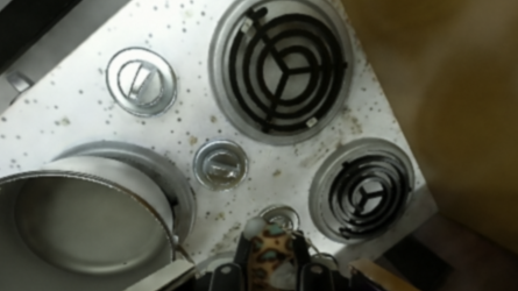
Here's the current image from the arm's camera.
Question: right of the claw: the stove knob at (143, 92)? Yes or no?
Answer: No.

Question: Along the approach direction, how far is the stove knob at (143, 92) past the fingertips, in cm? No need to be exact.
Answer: 8 centimetres.

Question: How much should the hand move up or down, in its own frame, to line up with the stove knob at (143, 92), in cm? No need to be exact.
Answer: Up: 9 centimetres.

